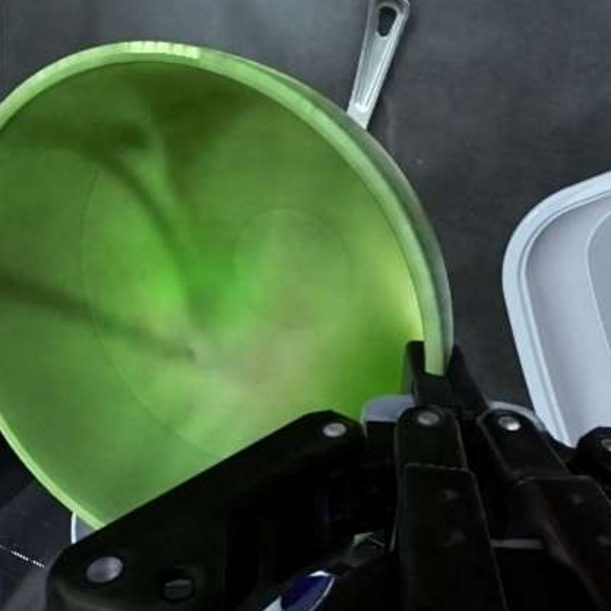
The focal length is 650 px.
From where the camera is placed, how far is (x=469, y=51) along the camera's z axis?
31.8 cm

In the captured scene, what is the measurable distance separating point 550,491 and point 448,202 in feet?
0.872

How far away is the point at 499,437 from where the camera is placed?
0.118 metres

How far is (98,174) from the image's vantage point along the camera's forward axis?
21.8 cm

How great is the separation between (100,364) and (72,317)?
19 millimetres

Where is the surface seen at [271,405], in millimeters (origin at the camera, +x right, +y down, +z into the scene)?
(-12, 38, 242)

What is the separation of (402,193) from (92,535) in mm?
93

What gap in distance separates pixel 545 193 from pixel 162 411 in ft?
0.713

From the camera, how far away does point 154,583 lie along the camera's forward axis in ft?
0.264

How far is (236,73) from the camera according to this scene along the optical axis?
5.63 inches

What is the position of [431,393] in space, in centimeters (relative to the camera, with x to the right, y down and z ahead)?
(2.7, 1.9, 13.7)

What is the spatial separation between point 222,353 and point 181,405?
0.025 meters

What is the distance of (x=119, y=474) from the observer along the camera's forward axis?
217mm

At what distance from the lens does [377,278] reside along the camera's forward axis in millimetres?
222

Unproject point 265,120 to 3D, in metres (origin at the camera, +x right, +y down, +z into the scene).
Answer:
(-0.012, -0.056, 0.204)

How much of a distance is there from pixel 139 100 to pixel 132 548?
14.2 centimetres

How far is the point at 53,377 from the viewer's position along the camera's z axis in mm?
221

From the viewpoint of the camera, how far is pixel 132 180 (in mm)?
225
